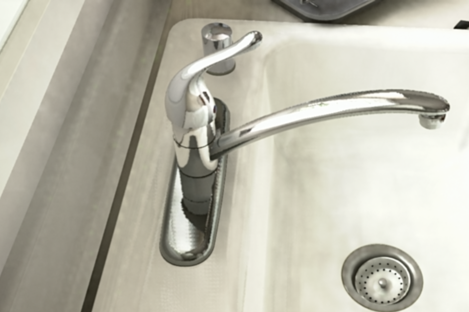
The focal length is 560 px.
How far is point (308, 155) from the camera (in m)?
0.925
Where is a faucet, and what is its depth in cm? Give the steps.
Position in the image: (181, 241)
Edge pixels: (186, 266), (200, 127)
Size in the image = √((200 - 186)² + (266 - 127)²) = 140 px
True size ≈ 14.0 cm
Distance from the camera = focal length × true size / size in the image = 560 × 14.0 / 140 = 56.0 cm
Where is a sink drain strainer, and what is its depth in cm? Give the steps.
Position in the image: (379, 281)
Edge pixels: (357, 272), (408, 289)
Size in the image = √((408 - 357)² + (289 - 272)²) = 54 px
True size ≈ 7.8 cm
Distance from the camera = focal length × true size / size in the image = 560 × 7.8 / 54 = 80.9 cm
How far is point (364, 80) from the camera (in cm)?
85.1
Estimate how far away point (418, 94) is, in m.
0.497
